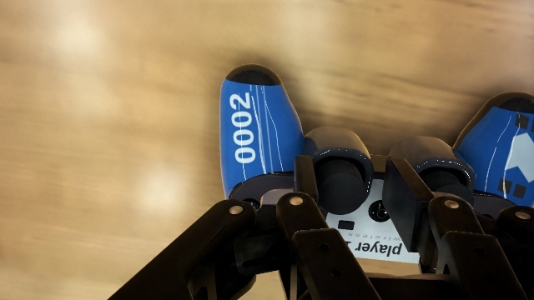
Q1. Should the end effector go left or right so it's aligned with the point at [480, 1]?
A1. right

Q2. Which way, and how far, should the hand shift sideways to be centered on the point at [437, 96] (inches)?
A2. 2.0 in to the right

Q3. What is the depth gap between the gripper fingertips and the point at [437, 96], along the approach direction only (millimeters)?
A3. 41 mm

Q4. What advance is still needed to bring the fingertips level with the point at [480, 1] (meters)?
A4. 0.041 m

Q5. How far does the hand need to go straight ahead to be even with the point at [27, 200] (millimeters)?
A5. 43 mm

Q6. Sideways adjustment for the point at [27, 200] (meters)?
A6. 0.173 m to the left

